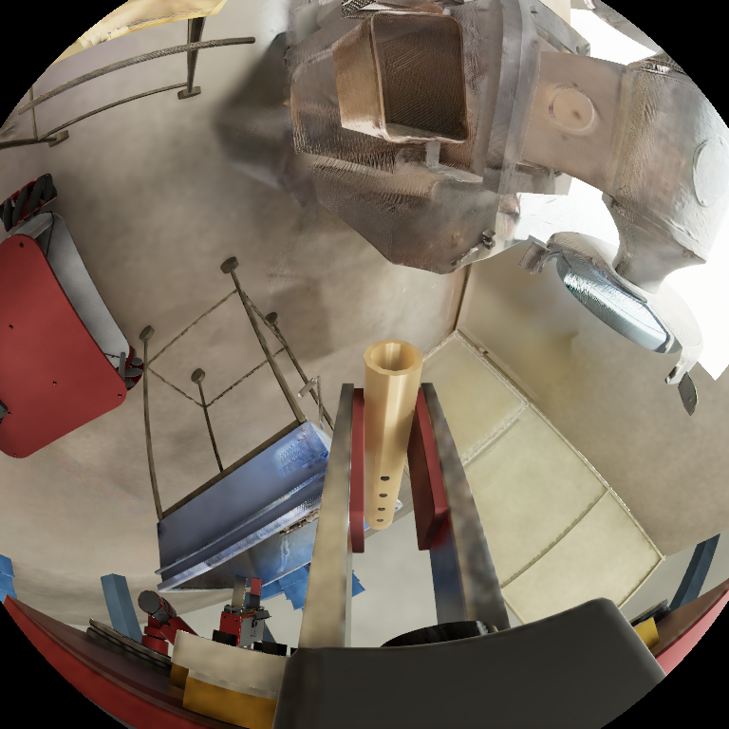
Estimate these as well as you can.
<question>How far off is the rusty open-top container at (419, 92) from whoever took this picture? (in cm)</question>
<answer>The depth is 29 cm.</answer>
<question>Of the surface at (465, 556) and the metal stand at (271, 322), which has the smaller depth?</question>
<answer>It's the surface at (465, 556).</answer>
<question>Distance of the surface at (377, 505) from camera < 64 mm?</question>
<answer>No</answer>
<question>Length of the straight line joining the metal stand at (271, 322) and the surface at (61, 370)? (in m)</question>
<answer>Around 0.76 m.</answer>
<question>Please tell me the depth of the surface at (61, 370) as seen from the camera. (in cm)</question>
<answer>Somewhere near 46 cm.</answer>
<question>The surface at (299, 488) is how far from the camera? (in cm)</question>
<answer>Estimated at 40 cm.</answer>
